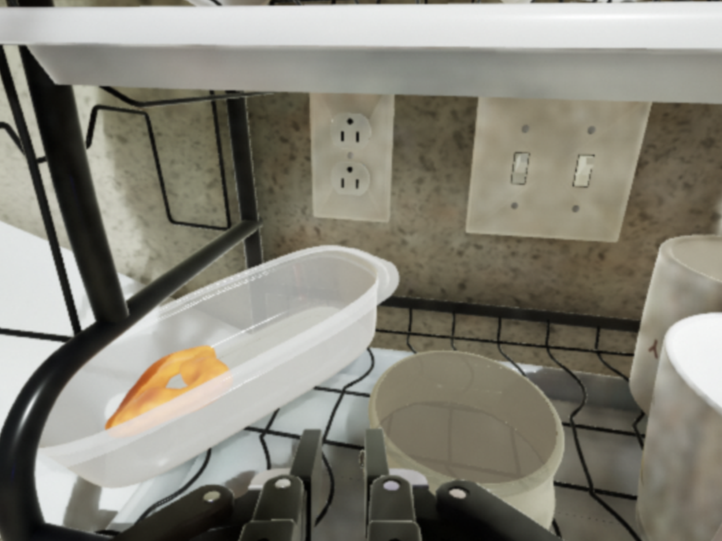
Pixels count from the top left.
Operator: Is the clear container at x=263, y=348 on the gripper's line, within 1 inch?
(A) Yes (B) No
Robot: B
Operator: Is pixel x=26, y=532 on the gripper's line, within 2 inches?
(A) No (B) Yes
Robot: A
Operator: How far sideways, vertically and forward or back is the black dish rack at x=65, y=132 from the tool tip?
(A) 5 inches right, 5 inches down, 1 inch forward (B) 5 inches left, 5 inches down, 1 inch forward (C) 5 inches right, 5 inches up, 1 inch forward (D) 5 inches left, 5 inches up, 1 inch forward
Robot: D
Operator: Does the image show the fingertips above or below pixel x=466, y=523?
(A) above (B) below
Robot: A
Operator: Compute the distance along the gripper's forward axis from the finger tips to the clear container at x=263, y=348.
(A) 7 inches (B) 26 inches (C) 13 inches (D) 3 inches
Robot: A
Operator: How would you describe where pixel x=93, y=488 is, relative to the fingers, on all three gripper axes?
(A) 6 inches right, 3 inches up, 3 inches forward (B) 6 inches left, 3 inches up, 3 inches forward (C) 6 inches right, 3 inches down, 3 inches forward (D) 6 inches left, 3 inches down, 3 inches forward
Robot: D
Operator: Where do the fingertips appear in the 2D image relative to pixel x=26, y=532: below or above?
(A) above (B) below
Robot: A
